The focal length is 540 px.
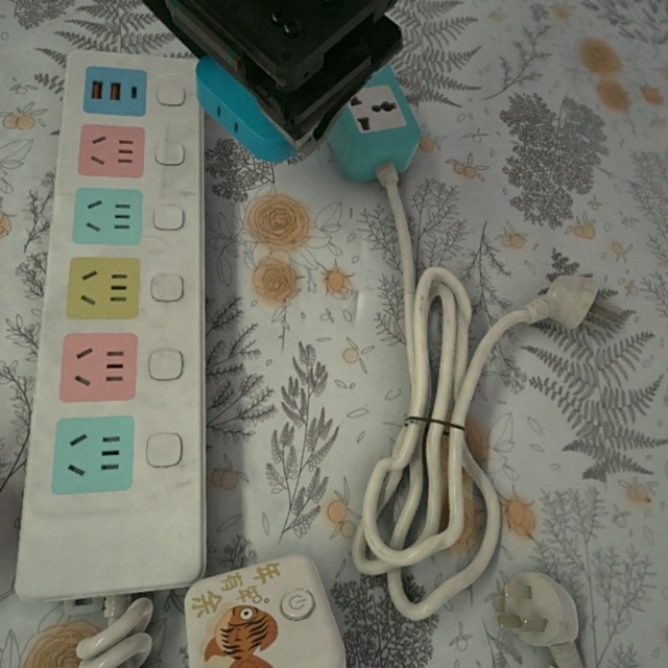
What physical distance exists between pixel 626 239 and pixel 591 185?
49 mm

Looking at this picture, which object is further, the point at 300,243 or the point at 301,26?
the point at 300,243

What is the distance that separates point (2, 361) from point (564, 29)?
0.491 meters

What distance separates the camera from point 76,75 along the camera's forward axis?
1.031 ft

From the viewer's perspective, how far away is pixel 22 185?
0.318m

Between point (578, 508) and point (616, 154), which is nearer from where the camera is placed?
point (578, 508)

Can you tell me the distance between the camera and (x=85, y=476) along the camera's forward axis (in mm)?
245

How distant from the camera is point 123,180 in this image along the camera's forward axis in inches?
11.73

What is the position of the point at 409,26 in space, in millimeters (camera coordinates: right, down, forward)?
(59, -241, 423)

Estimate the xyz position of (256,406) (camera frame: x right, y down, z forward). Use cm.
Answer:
(-4.3, 4.0, 30.1)

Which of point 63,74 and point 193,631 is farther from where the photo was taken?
point 63,74

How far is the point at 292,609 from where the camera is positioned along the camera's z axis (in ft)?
0.705

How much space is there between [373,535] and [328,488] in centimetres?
3.9

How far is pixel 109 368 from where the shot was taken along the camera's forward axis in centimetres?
26.3

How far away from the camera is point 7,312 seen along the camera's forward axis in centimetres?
29.2

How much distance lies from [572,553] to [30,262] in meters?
0.348

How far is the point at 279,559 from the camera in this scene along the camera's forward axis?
9.41 inches

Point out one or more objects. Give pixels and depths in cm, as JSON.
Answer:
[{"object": "white power strip", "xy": [81, 463], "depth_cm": 24.6}]
